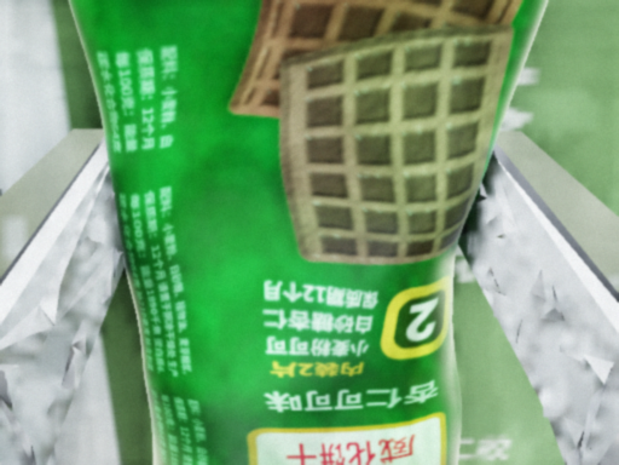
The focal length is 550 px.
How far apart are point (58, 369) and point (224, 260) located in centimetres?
2.2

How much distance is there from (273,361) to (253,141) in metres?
0.029

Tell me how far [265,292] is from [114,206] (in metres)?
0.020

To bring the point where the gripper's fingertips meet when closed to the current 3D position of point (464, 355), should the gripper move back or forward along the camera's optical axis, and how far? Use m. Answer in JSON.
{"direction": "forward", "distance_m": 0.029}

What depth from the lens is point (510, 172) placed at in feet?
0.204

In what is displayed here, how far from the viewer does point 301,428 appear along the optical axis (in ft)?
0.253

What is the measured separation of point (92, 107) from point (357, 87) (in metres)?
0.047

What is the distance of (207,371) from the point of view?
71 mm

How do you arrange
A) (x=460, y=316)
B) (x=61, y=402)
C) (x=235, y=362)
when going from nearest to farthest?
1. (x=61, y=402)
2. (x=235, y=362)
3. (x=460, y=316)

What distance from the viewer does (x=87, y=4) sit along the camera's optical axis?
5.2 cm

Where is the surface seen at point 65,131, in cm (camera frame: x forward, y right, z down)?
(8.3, -3.7, -1.5)

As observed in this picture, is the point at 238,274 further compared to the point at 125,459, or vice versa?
the point at 125,459

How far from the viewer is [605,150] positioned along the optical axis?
8.7 centimetres

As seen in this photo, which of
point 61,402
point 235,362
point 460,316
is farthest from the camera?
point 460,316

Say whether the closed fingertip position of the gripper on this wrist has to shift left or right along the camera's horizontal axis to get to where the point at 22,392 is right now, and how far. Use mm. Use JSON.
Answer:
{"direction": "left", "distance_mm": 20}

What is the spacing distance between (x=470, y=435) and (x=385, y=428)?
0.039m

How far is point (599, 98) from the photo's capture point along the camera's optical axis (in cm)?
8.4

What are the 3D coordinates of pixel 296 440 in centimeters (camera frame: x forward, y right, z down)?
(7.8, -0.2, 3.0)

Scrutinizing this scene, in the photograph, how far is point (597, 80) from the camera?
0.083 meters

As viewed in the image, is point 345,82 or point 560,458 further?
point 560,458

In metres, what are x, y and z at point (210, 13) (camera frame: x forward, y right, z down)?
(0.051, -0.009, -0.020)

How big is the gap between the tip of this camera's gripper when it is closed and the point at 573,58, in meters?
0.046

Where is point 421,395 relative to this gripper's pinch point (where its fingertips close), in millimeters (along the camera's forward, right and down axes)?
(5, 17, 28)

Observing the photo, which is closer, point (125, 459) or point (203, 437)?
point (203, 437)

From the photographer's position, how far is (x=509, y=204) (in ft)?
0.191

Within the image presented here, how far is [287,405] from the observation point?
74 millimetres
